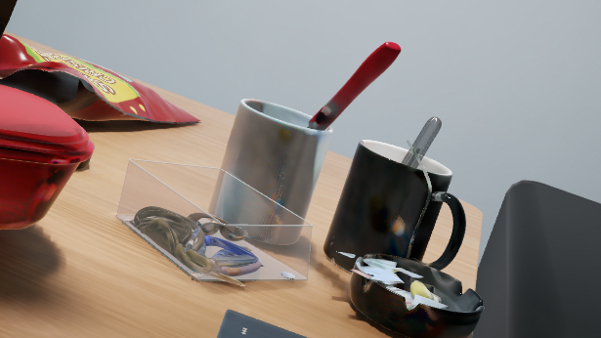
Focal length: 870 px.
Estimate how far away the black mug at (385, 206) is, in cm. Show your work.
Actual span ~ 9.9 cm
Edges: (337, 206), (461, 206)
Apparent span = 461 - 337 = 124 px
Distance = focal length * actual span / apparent span = 870 * 9.9 / 124 = 69.5 cm
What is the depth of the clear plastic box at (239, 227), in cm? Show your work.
Actual span ~ 14.0 cm
Edges: (116, 214), (311, 235)
Apparent span = sqrt((311 - 116)**2 + (235 - 214)**2) = 196 px
Distance = focal length * actual span / apparent span = 870 * 14.0 / 196 = 62.1 cm
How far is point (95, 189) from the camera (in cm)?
67.7
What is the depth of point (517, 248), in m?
1.196
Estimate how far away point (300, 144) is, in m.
0.662
